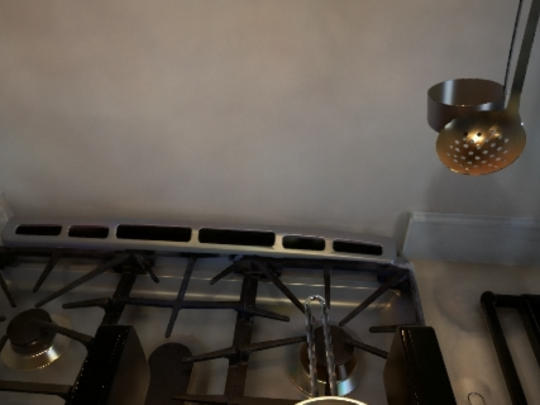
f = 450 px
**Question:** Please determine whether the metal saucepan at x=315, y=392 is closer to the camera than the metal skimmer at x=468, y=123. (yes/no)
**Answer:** no

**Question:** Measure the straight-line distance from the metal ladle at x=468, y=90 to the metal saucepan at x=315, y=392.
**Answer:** around 373 mm

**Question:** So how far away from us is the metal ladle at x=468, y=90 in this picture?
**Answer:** around 489 mm

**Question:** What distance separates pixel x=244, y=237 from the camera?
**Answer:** around 799 mm

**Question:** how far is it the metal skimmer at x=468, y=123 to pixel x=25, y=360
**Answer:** around 715 mm

